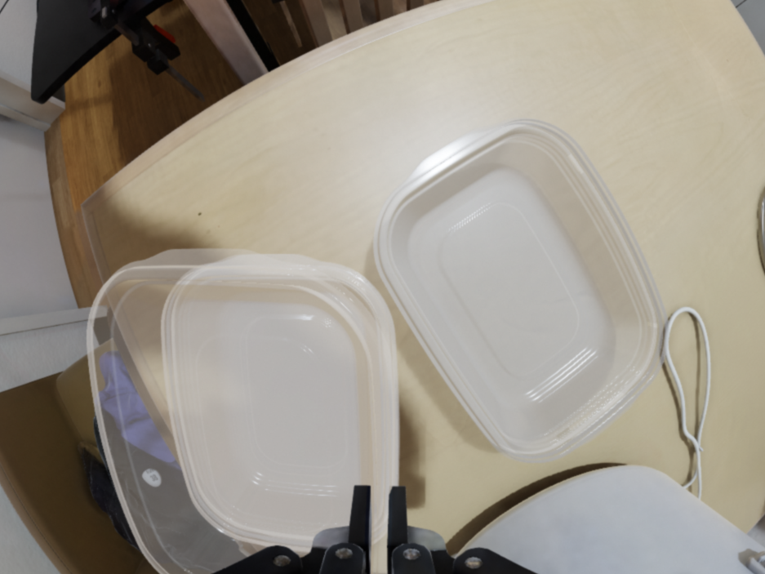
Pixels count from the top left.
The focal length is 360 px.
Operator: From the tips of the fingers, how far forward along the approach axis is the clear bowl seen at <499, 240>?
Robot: about 115 mm
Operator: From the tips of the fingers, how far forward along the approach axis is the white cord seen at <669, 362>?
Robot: about 117 mm
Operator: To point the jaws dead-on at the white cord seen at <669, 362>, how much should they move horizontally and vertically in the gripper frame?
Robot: right 257 mm, up 7 mm
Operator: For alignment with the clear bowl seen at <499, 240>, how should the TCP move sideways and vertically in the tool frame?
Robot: right 81 mm, up 115 mm
